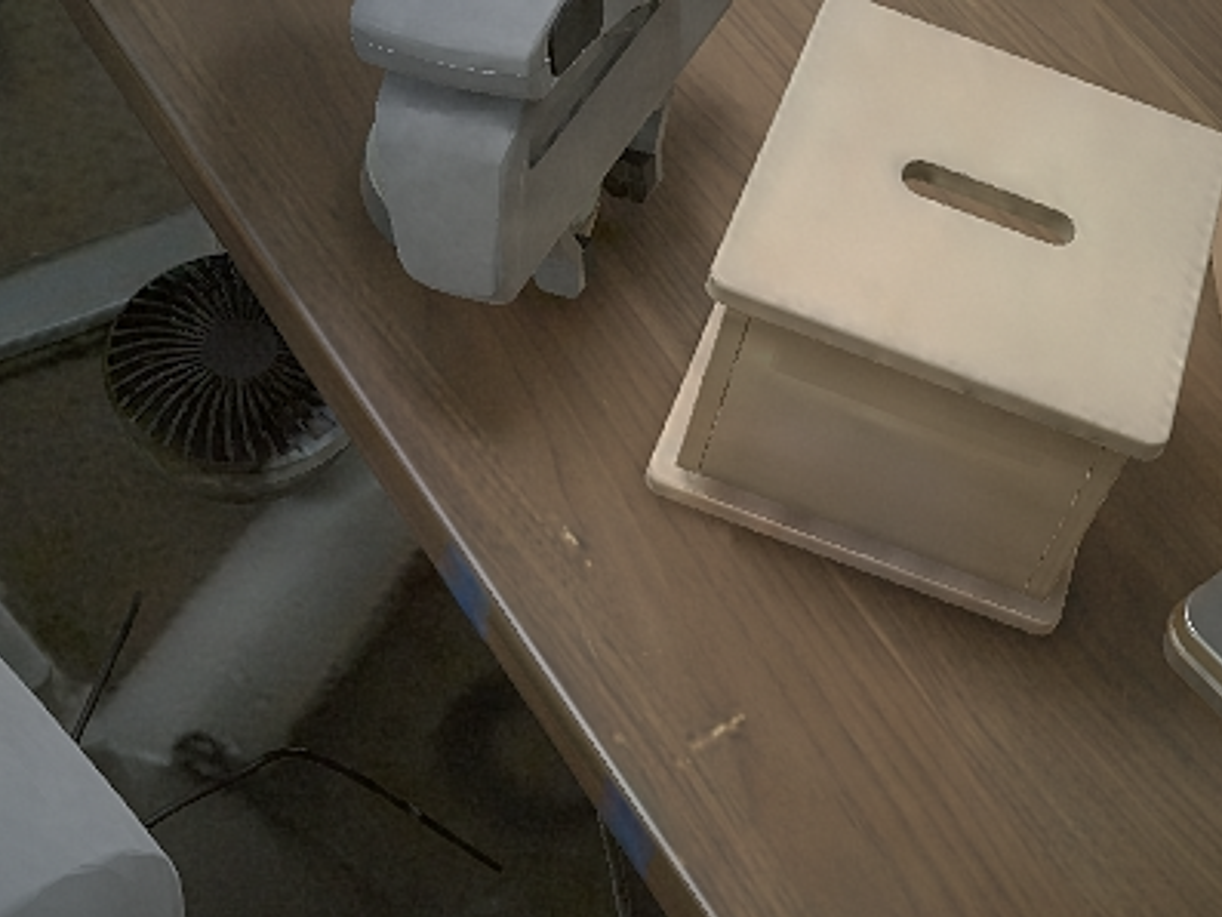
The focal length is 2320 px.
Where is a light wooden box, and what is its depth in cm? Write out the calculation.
Pixel: (857, 364)
Endpoints: (859, 568), (1046, 68)
Apparent size = √((1046 - 859)² + (568 - 68)²) = 534 px
Actual size ≈ 18.2 cm
Depth = focal length × actual size / apparent size = 2320 × 18.2 / 534 = 79.1 cm
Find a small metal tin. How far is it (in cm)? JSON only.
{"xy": [1174, 660], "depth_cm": 79.4}
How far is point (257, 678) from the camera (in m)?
1.706
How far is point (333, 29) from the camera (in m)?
0.889
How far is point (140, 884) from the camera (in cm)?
27.9
